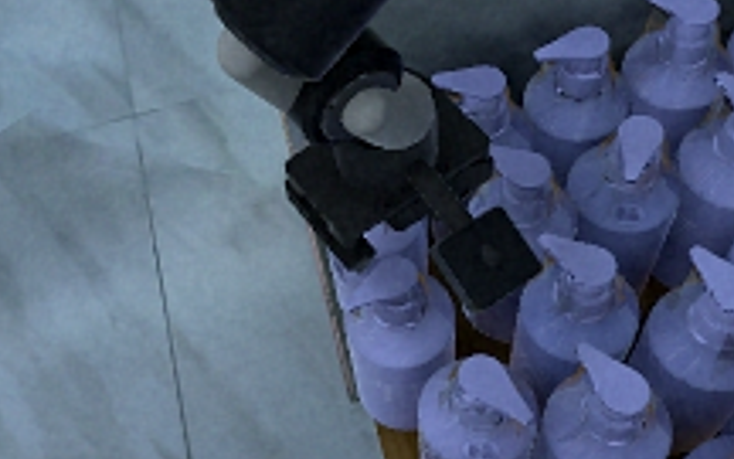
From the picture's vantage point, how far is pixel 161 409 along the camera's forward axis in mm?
1496

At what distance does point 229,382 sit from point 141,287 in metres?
0.242

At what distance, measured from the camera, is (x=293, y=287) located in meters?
1.591

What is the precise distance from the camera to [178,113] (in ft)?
5.859

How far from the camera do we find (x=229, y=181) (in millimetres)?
1702

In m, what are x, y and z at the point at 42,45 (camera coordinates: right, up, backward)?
(-0.665, 0.376, -1.897)

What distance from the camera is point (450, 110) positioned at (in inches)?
22.27

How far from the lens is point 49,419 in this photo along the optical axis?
149.8cm

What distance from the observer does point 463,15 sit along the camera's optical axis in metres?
0.777

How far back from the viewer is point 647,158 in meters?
0.685

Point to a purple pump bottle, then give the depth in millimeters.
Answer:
(406, 300), 655 millimeters

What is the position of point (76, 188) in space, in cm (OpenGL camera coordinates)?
(-53.9, 7.6, -171.8)
